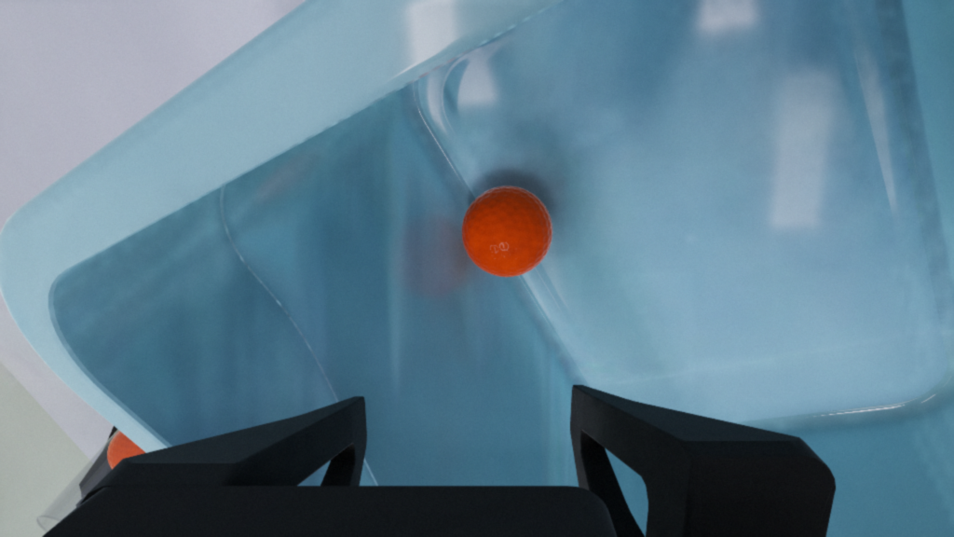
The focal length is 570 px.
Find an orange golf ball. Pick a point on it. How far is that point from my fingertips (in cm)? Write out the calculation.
Where the fingertips would meet: at (468, 412), depth ≈ 15.6 cm
Orange golf ball: at (519, 218), depth ≈ 25.2 cm
Forward = object depth − fingertip depth = 25.2 − 15.6 = 9.6 cm
Right of the fingertips ≈ 2.1 cm
Down from the fingertips ≈ -6.1 cm
Straight-line distance = √(forward² + right² + down²) = √(9.6² + 2.1² + (-6.1)²) = 11.6 cm
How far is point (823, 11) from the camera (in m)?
0.204
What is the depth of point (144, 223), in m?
0.096
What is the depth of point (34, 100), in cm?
33.7
